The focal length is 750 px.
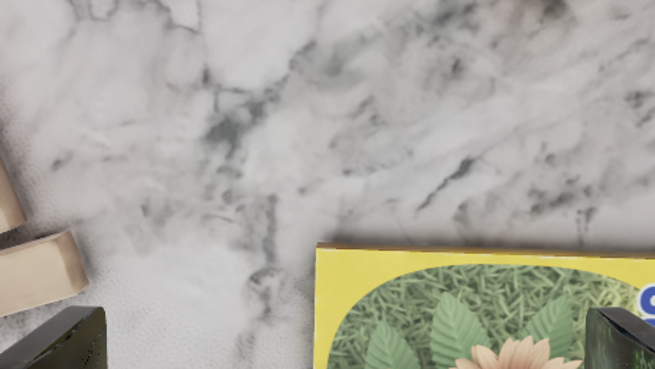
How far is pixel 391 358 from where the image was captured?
30.8 cm

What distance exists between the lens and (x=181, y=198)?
314 millimetres

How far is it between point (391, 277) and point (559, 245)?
70 mm

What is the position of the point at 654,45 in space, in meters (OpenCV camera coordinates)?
(0.127, -0.054, 0.290)

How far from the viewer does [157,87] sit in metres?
0.306

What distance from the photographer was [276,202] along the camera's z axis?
311 mm

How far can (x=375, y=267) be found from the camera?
0.994 ft

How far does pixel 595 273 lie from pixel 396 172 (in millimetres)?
88

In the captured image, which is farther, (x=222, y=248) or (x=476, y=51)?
(x=222, y=248)

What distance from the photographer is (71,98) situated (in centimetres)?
30.9

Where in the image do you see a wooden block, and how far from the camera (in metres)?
(36, 263), 0.306 metres

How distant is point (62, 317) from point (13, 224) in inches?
7.91

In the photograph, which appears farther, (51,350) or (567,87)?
(567,87)

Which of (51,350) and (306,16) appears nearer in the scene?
(51,350)

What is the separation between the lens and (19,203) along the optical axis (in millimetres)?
316

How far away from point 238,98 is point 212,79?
1.3cm

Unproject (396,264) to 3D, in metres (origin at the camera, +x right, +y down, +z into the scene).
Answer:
(0.027, 0.032, 0.302)

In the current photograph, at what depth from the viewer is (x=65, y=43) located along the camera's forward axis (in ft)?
1.002
